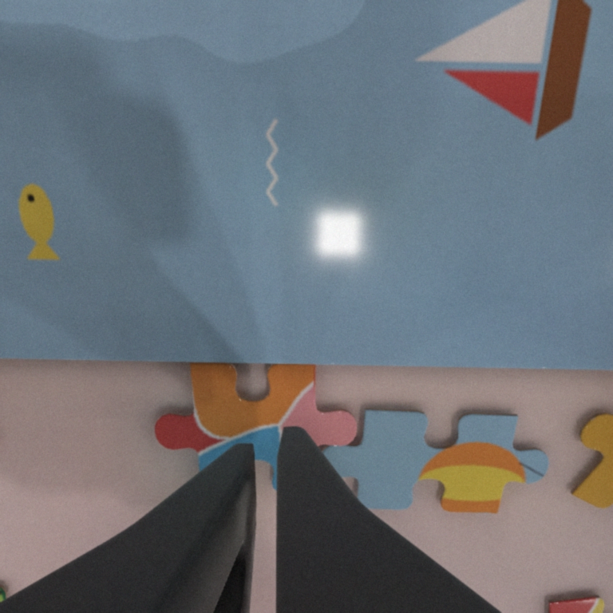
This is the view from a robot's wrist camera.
Query: Pixel (x=179, y=40) sits on which side of the fingers, left or right?
Result: left
Query: How far past the fingertips, in the pointing direction, is pixel (x=555, y=492) in cm? Leave out the unit.
Result: 1.3
Query: gripper to pixel (x=555, y=492): go left or go right?
Result: right
Query: Shift the hand to face pixel (x=419, y=272): how much over and up or down in cm? Leave out the unit. Count right and down as positive.
Result: [2.3, -3.0]
